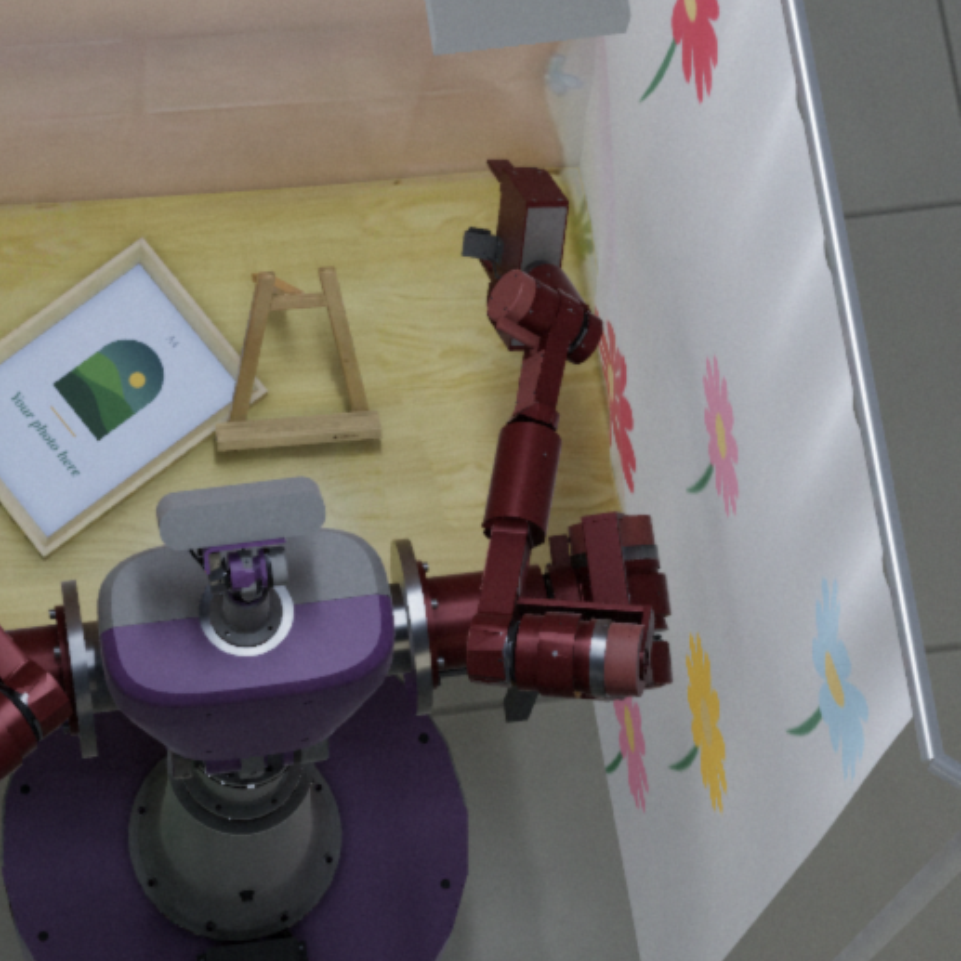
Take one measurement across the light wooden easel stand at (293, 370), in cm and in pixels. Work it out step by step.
True span: about 18.0 cm
Opposite edges: (286, 282), (299, 443)
Span in the image = sqrt((299 - 286)^2 + (443 - 282)^2) = 162 px
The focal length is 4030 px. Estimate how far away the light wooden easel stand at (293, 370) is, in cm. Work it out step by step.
Depth = focal length * true span / span in the image = 4030 * 18.0 / 162 = 447.8 cm
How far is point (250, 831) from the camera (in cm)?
436.9
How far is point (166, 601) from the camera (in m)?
3.88
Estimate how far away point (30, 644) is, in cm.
393.1
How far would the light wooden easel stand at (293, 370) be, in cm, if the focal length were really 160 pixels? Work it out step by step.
Depth = focal length * true span / span in the image = 160 * 18.0 / 162 = 17.8 cm
